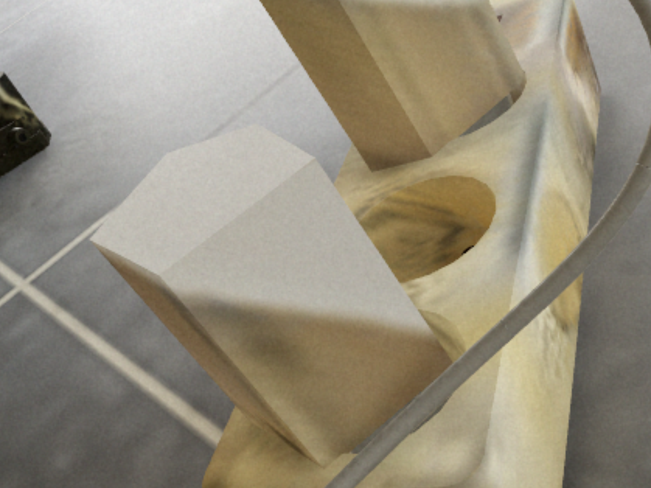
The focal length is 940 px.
Looking from the camera, how much further away is point (497, 70) than point (281, 266)? Answer in mm.
=> ~86 mm.
Depth of the white charger at (364, 352) from the viewer? Answer in mm.
=> ~165 mm.
Depth comparison between point (415, 362) and point (570, 6): which is farther?
=> Point (570, 6).
Find the distance between point (497, 400) and the camera. Answer in mm.
=> ~164 mm.
Say how far the white charger at (364, 352) is from point (317, 184). Answer in mm.
=> ~32 mm.
Checking: how far is point (317, 184) from my camera right now? Answer in mm.
=> ~153 mm.
Give the depth of point (170, 173) relative to the camera. Answer in mm.
=> ~172 mm.
